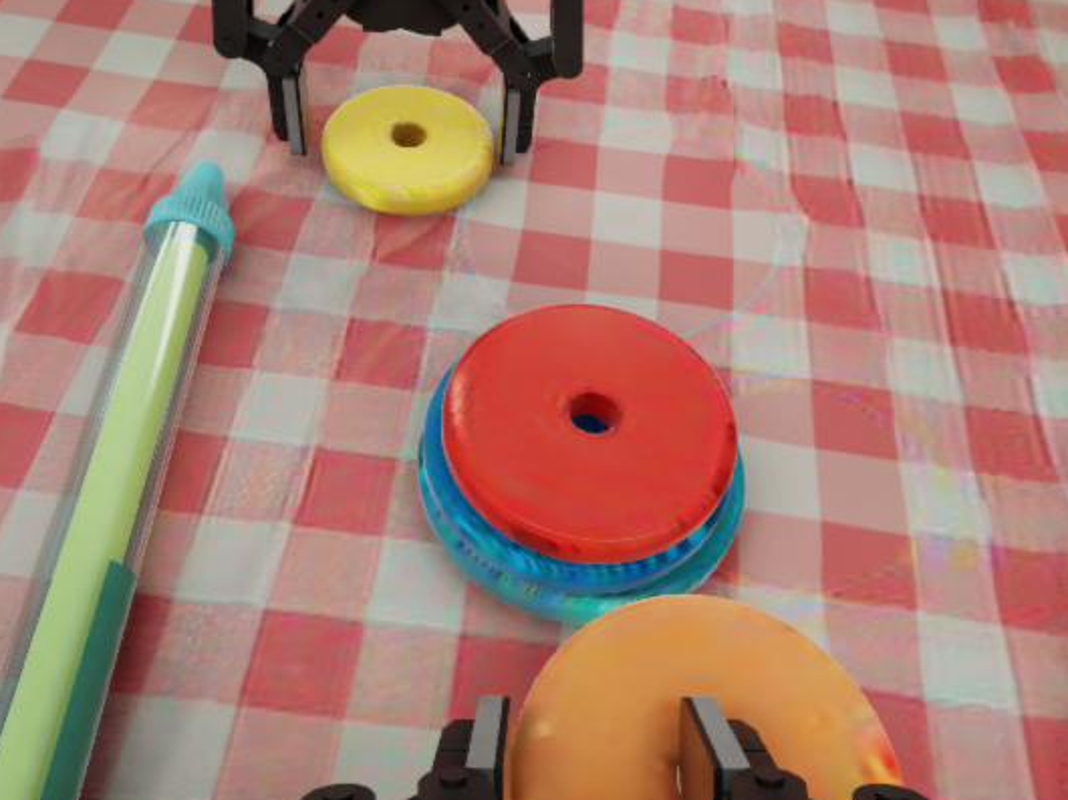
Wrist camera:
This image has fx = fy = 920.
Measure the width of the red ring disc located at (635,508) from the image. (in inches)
~3.8 inches
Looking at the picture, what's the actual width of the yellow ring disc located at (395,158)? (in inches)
~3.0 inches
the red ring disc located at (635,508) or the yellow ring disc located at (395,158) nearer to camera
The red ring disc
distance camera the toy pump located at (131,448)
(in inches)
~11.7 inches
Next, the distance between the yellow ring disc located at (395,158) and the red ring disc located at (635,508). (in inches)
~8.2 inches
